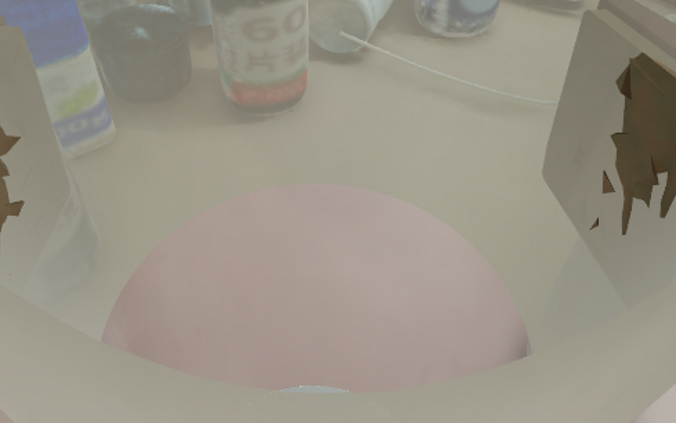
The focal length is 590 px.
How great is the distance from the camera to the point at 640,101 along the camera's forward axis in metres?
0.06

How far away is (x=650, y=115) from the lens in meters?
0.05

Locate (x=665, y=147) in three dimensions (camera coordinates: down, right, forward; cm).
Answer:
(-0.6, 2.8, 5.2)

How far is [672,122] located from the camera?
0.167 ft

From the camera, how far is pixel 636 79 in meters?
0.06

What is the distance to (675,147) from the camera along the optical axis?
0.168 ft

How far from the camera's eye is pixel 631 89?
0.06m

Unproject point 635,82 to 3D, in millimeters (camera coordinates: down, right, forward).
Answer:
(-12, 28, 56)

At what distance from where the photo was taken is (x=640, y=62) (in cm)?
5.5

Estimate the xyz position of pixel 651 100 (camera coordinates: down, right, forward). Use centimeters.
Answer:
(-1.0, 2.8, 5.3)

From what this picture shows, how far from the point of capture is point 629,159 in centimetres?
5.8

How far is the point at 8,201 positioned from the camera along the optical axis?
5.7 centimetres
